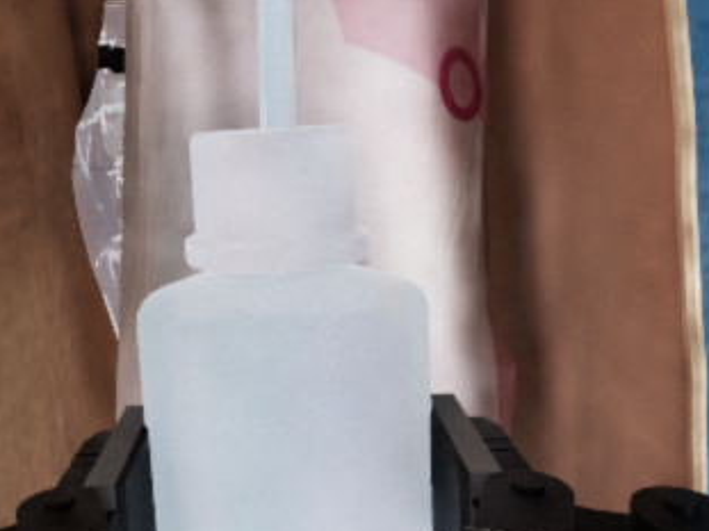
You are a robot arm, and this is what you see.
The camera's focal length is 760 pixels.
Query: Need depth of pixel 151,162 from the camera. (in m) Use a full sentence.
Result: The distance between the lens and pixel 151,162 is 0.179 m.
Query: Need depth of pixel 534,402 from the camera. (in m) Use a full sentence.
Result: The distance between the lens and pixel 534,402 is 0.214 m.
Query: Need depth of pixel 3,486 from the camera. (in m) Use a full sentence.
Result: The distance between the lens and pixel 3,486 is 0.160 m.
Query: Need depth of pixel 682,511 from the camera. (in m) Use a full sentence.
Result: The distance between the lens and pixel 682,511 is 0.106 m.
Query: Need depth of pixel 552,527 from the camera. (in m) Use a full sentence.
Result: The distance between the lens and pixel 552,527 is 0.103 m.
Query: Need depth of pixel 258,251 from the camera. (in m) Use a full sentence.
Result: The distance between the lens and pixel 258,251 is 0.122 m.
